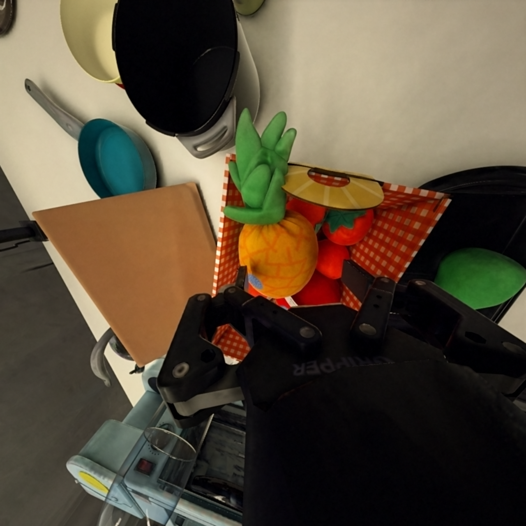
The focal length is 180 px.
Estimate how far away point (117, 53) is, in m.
0.152
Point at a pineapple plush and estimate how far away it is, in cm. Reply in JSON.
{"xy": [285, 269], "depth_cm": 15.3}
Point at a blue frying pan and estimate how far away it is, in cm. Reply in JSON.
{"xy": [104, 151], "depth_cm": 27.6}
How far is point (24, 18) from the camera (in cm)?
22.8
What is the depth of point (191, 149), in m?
0.169
